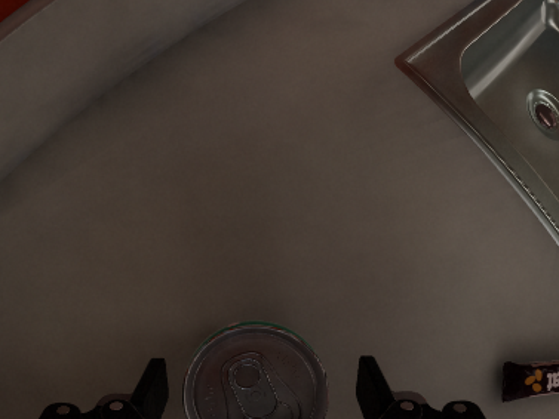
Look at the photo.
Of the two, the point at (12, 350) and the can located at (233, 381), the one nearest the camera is the can located at (233, 381).
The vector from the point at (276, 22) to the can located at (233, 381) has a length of 0.279 m.
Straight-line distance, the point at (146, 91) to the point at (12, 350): 0.214 m.
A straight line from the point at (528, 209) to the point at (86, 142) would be 0.345 m long.
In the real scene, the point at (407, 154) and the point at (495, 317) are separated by 0.136 m, point to point.
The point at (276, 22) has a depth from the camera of 0.306 m.
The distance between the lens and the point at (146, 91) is 0.280 m.
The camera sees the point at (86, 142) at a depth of 0.265 m.
